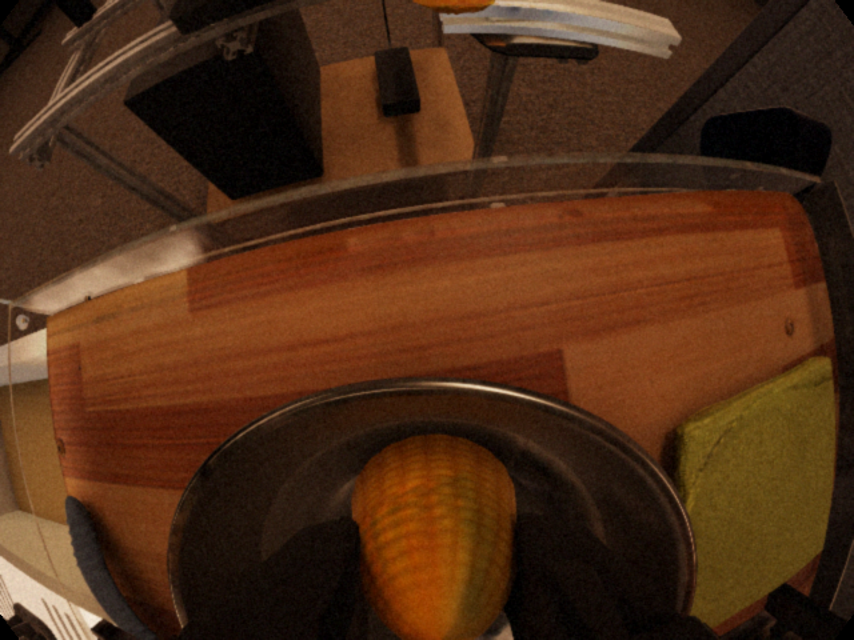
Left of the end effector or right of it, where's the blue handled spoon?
left
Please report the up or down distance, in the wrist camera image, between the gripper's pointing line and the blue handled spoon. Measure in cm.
3.5 down
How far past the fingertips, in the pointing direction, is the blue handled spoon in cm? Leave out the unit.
2.1
